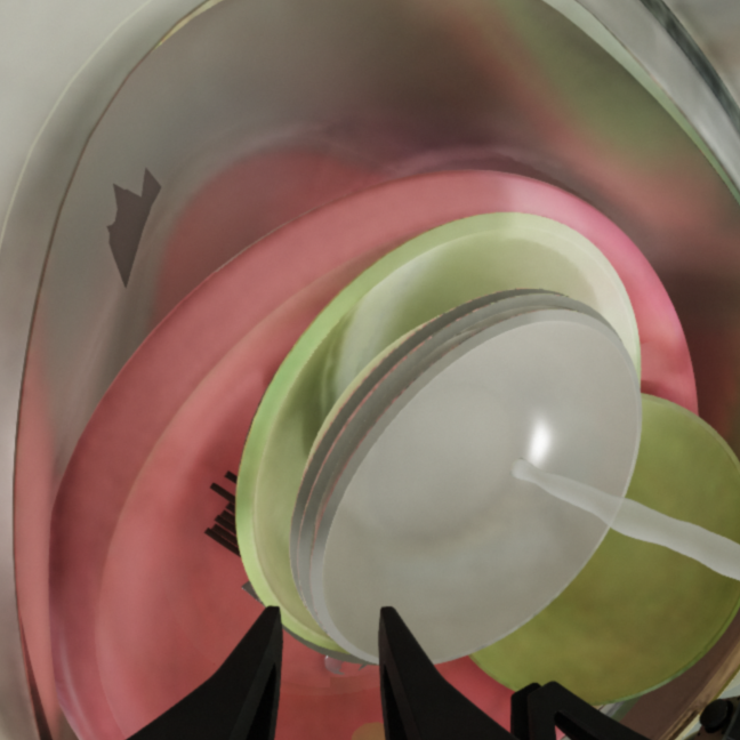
Query: Would lining up on pixel (250, 233) mean heading right? Return a boolean.
Result: false
Query: Would lining up on pixel (508, 247) mean heading right? Return a boolean.
Result: true
Query: Would lining up on pixel (420, 151) mean heading right? Return a boolean.
Result: true
Query: How far must I push the gripper forward so the fingertips line up with pixel (420, 151)?
Result: approx. 130 millimetres
Query: Is the gripper going to be short of pixel (250, 233) even after moving 110 millimetres in the direction it points? Return a boolean.
Result: true
Query: depth from camera for pixel (508, 247)
Result: approx. 172 millimetres
